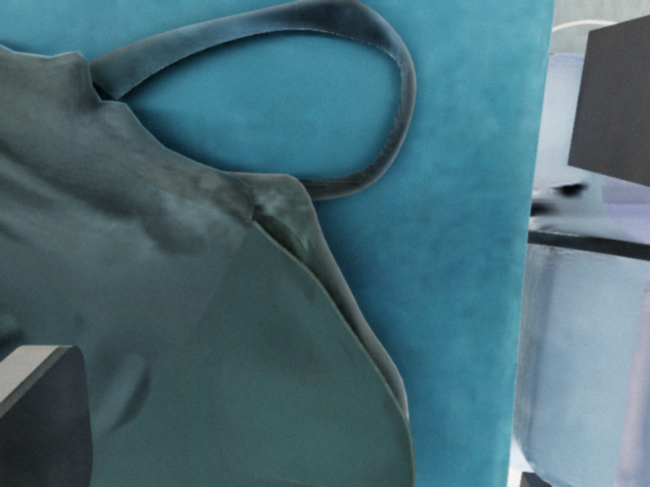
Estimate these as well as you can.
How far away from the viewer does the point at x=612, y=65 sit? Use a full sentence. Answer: In this image, the depth of the point at x=612, y=65 is roughly 627mm.
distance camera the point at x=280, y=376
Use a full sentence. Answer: The point at x=280, y=376 is at a depth of 336mm.
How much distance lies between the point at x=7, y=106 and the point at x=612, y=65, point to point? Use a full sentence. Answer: The vector from the point at x=7, y=106 to the point at x=612, y=65 has a length of 533mm.
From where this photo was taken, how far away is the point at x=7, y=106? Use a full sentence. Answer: The point at x=7, y=106 lies at roughly 325mm from the camera.
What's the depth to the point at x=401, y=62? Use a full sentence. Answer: Looking through the camera, the point at x=401, y=62 is about 360mm away.
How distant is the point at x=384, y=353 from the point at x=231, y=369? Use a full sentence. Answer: A straight line from the point at x=231, y=369 to the point at x=384, y=353 would be 89mm long.
